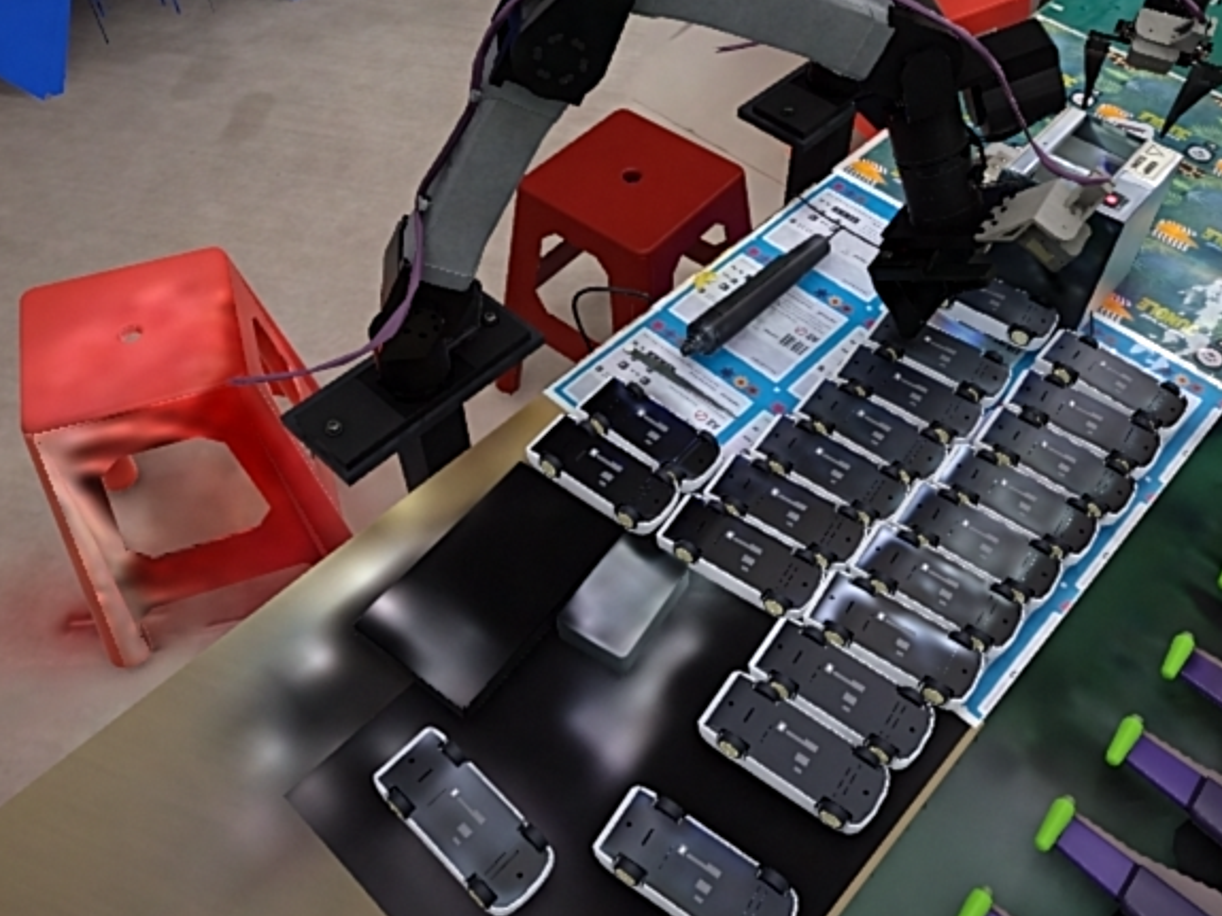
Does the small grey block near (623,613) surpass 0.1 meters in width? No.
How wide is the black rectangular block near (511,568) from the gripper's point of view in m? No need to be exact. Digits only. 0.11
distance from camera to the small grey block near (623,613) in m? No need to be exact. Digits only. 0.81
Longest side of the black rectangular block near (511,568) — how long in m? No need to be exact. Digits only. 0.19
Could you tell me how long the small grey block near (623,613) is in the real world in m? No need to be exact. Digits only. 0.10
